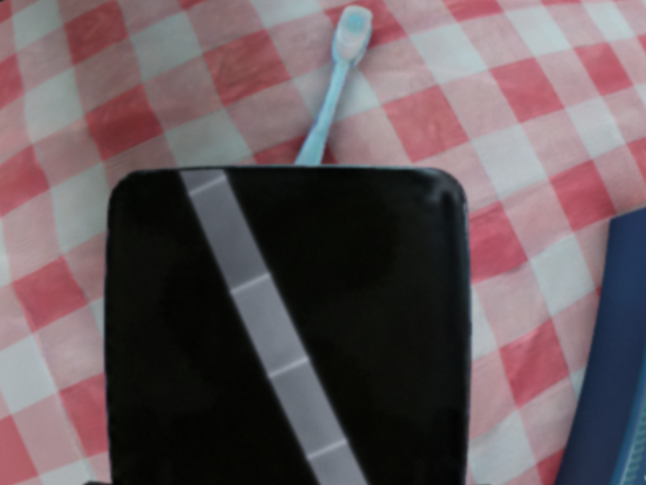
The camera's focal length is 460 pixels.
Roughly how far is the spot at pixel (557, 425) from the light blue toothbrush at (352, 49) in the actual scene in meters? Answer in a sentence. Measured point to point, the spot at pixel (557, 425) and the light blue toothbrush at (352, 49) are 0.193 m apart.
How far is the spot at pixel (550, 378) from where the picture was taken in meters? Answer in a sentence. The spot at pixel (550, 378) appears at a camera distance of 0.186 m.
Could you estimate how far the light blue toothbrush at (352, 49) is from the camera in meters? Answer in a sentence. Measured from the camera, the light blue toothbrush at (352, 49) is 0.193 m away.
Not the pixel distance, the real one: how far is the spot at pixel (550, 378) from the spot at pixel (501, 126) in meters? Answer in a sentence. Between the spot at pixel (550, 378) and the spot at pixel (501, 126), the distance is 0.119 m.
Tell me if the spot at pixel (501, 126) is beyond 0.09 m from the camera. Yes
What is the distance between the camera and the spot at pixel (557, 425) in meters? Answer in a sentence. The distance from the camera to the spot at pixel (557, 425) is 0.182 m.
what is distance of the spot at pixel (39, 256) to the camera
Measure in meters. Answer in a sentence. Relative to the camera, the spot at pixel (39, 256) sits at a depth of 0.180 m.
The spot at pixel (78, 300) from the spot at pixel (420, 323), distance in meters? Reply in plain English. Straight-line distance, the spot at pixel (78, 300) to the spot at pixel (420, 323): 0.154 m.
